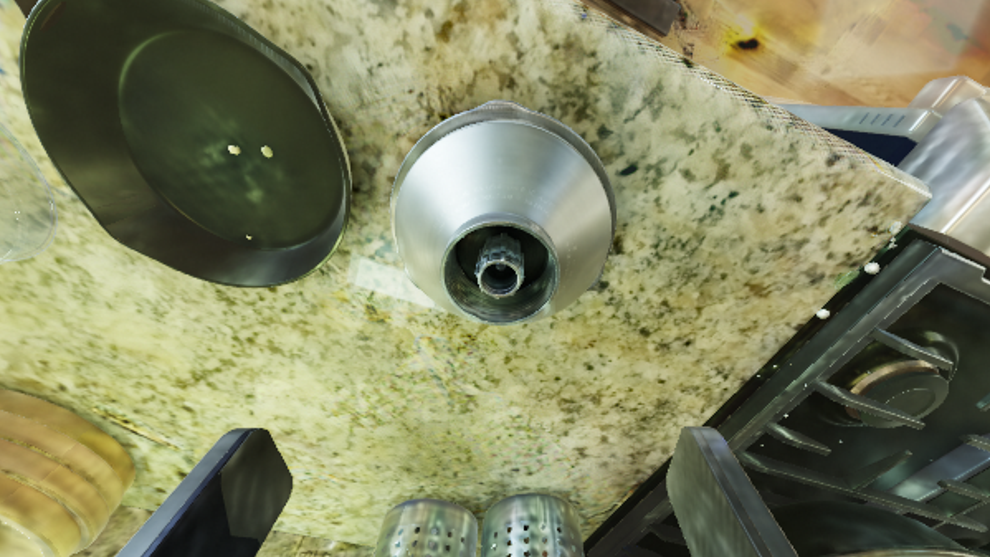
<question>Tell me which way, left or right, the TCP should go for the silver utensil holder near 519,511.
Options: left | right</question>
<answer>right</answer>
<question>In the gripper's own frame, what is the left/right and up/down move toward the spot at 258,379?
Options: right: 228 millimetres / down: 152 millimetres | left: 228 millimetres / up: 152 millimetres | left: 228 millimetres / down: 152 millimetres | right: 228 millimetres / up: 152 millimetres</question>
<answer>left: 228 millimetres / down: 152 millimetres</answer>
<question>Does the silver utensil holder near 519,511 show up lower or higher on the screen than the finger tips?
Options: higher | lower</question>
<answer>lower</answer>
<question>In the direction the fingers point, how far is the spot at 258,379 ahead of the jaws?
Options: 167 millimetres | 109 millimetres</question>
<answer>167 millimetres</answer>
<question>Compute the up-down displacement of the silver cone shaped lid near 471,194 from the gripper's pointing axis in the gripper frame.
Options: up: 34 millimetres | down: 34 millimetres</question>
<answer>up: 34 millimetres</answer>
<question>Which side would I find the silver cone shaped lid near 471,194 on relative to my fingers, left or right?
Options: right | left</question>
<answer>left</answer>
